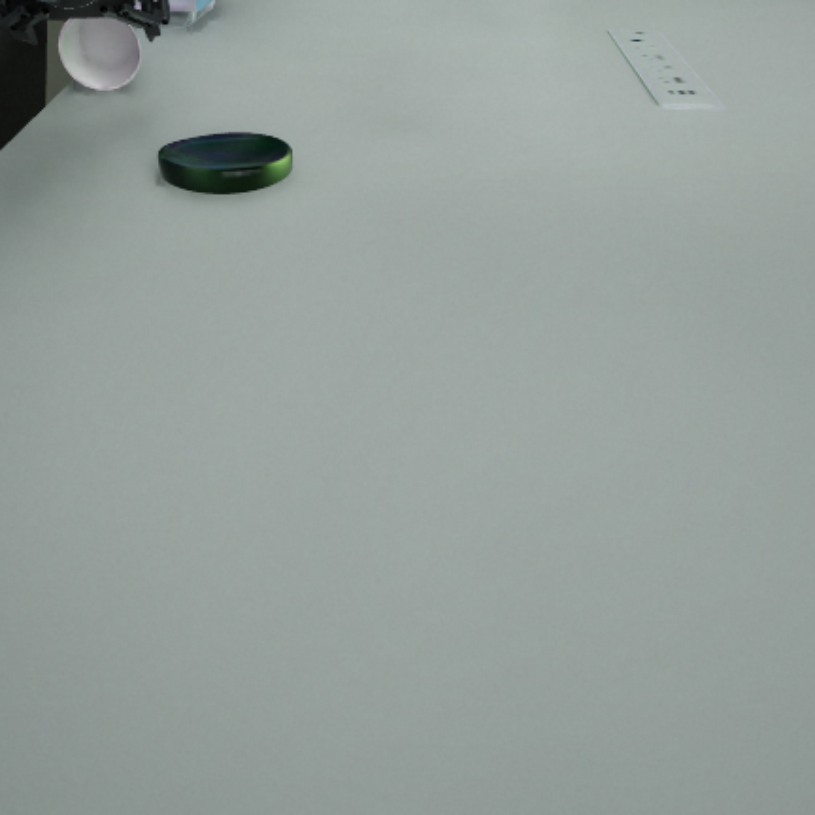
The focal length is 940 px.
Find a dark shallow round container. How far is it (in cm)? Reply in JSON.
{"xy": [217, 165], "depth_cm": 70.0}
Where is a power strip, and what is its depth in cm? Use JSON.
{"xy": [653, 57], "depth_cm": 103.3}
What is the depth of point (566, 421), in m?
0.472
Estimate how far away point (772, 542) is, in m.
0.403
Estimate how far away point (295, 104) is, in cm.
87.5
